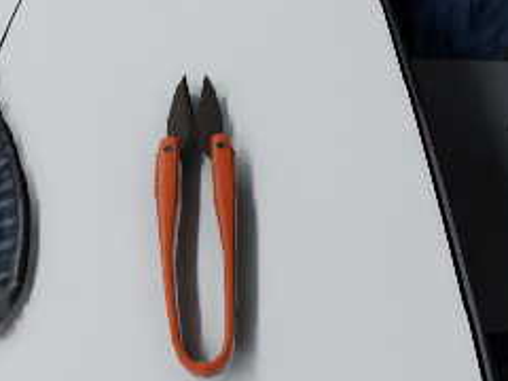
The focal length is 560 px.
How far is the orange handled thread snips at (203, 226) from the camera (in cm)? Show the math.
Real span ≈ 2.2 cm
Endpoints: (159, 226), (236, 226)
Apparent span = 236 - 159 = 77 px
Depth = focal length * real span / apparent span = 560 * 2.2 / 77 = 16.0 cm
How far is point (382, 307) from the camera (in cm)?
15.4
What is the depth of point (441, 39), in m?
1.180
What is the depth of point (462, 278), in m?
0.162
